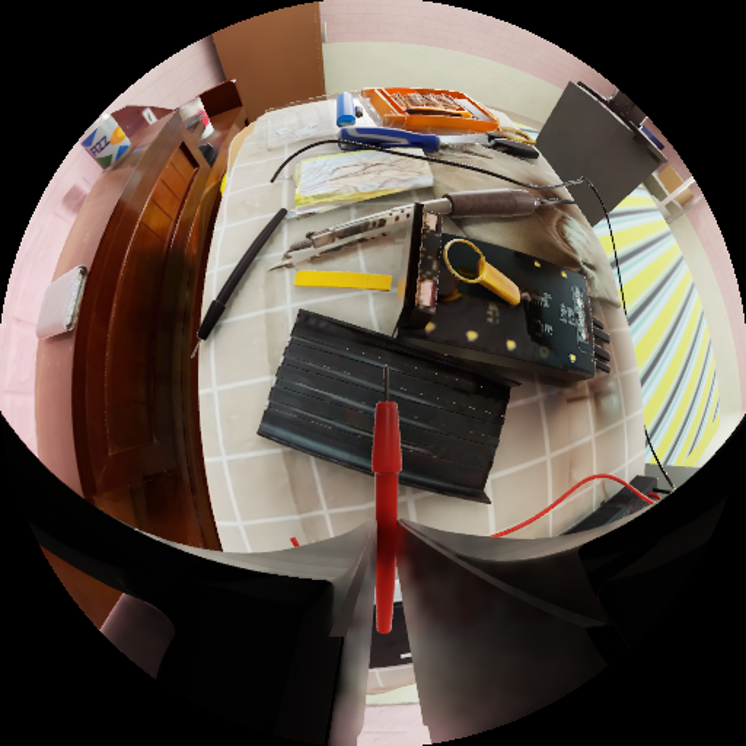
[request] Sideways move to line up with the orange tool case at (399, 121), please.
[reply] Right by 2.0 centimeters.
[request] Does aligning the hand with the soldering iron at (522, 203) involve moving right? Answer yes or no.
[reply] Yes.
[request] Along the line the hand is pointing, how far ahead of the fingertips does the orange tool case at (399, 121) lie?
[reply] Approx. 14.4 centimeters.
[request] To aim the TCP right at the black circuit board at (469, 274), is that up or down in the image?
[reply] Up.
